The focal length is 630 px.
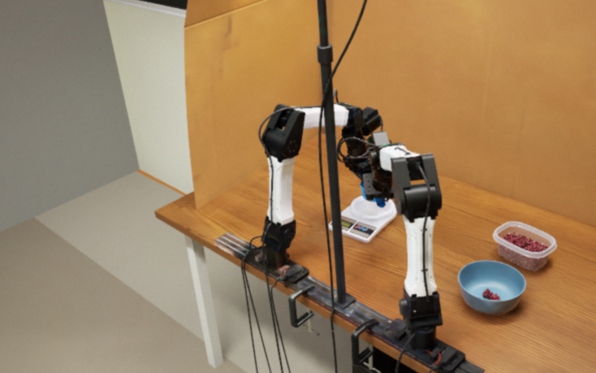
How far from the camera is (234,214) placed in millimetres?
2126

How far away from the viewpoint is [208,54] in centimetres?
197.8

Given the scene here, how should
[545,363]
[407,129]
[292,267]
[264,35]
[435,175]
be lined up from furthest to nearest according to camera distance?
[407,129]
[264,35]
[292,267]
[545,363]
[435,175]

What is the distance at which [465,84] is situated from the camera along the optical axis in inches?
80.61

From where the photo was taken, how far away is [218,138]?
7.086ft

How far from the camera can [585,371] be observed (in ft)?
4.686

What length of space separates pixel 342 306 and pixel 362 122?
20.80 inches

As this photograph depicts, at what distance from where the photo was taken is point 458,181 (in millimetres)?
2211

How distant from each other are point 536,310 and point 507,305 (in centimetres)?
9.9

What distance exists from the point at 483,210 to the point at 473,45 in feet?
1.713

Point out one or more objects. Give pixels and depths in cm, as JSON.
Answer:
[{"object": "clear plastic container", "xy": [501, 230], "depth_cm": 182.1}, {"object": "blue bowl", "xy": [491, 279], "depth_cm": 170.7}]

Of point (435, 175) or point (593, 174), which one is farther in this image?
point (593, 174)

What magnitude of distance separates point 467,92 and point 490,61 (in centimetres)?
13.7

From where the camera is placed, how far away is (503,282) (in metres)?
1.691

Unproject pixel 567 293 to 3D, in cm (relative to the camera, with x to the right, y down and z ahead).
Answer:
(70.9, 28.2, 166.1)

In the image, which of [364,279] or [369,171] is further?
[369,171]

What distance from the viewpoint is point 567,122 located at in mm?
1849

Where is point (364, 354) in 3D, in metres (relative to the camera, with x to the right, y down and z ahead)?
(0.167, 0.425, 1.594)
